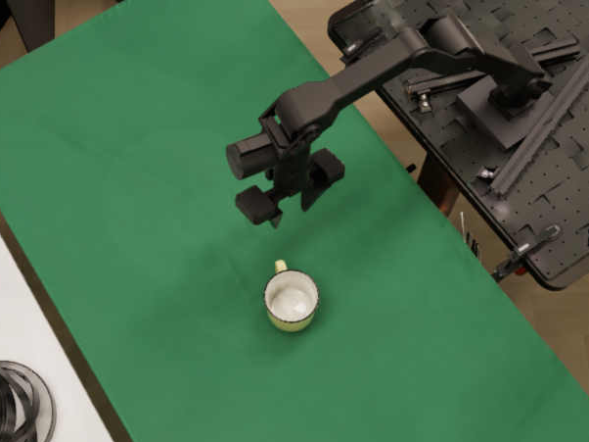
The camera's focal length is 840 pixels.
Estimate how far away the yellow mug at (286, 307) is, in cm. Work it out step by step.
True size ≈ 11.3 cm
Edges: (278, 328), (301, 271)
Size in pixels = √((301 − 278)² + (328 − 271)²) = 61 px
Depth = focal length × true size ÷ size in pixels = 840 × 11.3 ÷ 61 = 155.6 cm
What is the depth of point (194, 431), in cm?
145.1
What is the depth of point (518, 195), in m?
1.522
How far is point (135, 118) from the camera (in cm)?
168.3
